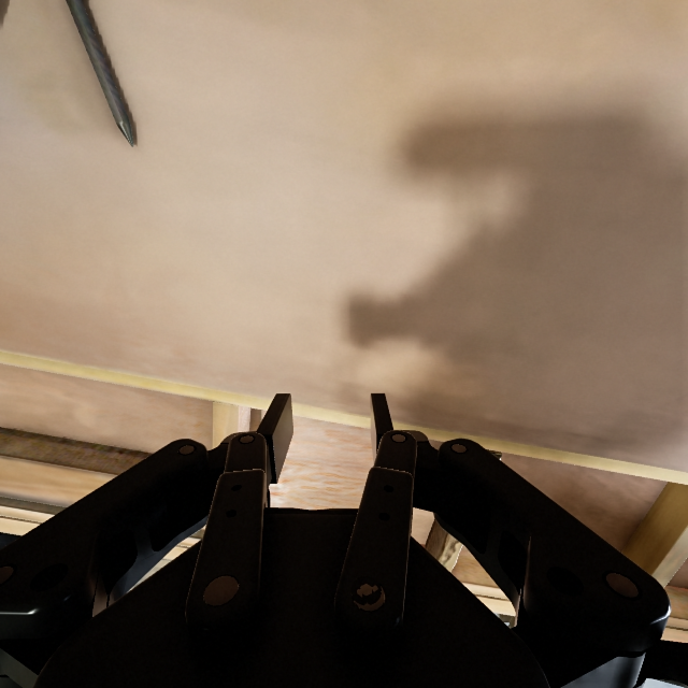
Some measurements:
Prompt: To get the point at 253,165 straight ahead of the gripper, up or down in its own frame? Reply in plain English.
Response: You'd move up.

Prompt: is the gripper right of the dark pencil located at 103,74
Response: yes

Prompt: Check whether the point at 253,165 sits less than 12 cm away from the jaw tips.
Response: no

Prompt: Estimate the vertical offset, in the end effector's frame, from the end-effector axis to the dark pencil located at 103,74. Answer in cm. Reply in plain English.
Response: Offset is 16.6 cm up.

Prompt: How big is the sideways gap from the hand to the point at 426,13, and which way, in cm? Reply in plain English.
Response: It's 4.7 cm right.

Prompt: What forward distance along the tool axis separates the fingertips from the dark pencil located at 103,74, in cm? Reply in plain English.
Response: Estimated 7.6 cm.

